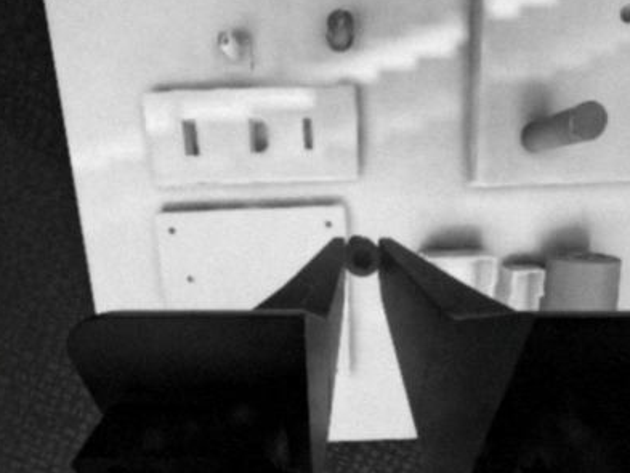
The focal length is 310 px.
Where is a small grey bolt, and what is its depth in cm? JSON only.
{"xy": [366, 254], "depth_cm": 10.9}
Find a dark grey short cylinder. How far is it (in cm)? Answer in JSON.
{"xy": [560, 127], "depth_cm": 13.9}
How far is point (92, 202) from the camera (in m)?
0.186
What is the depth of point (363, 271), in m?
0.105
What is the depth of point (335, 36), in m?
0.158
